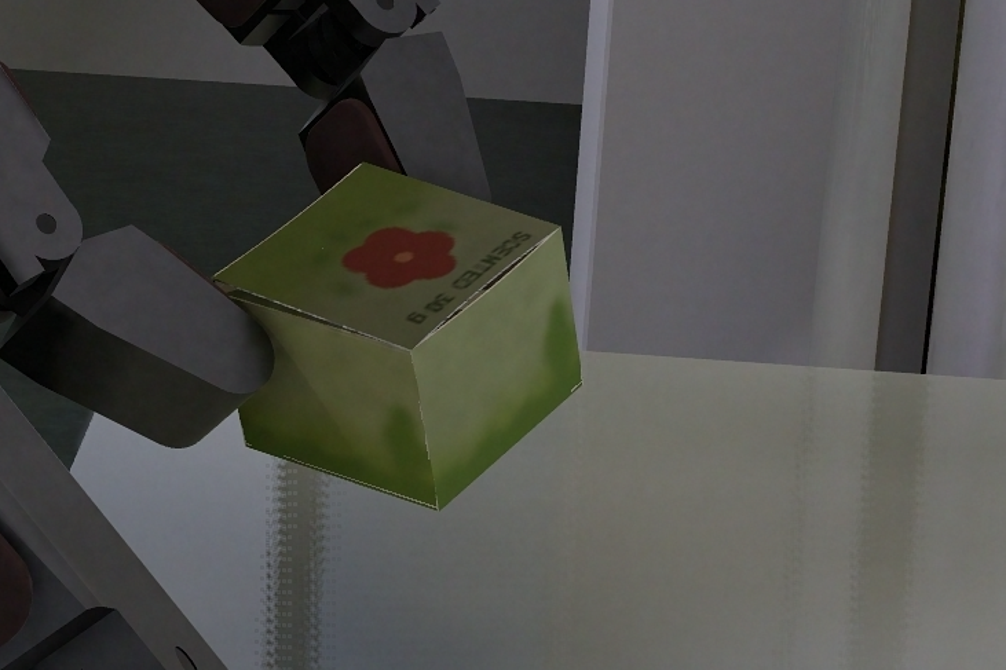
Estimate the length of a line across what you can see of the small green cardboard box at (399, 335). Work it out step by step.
True size: about 8.9 cm
Edges: (213, 275), (573, 392)
Apparent size = sqrt((573 - 213)^2 + (392 - 275)^2) = 379 px
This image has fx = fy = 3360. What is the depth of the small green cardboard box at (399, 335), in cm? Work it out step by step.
Distance = focal length * true size / apparent size = 3360 * 8.9 / 379 = 78.9 cm
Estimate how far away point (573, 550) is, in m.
0.891
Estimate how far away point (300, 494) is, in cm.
92.5
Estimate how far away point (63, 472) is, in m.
0.392
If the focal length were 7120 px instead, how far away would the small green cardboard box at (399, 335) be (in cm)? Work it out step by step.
Distance = focal length * true size / apparent size = 7120 * 8.9 / 379 = 167.2 cm
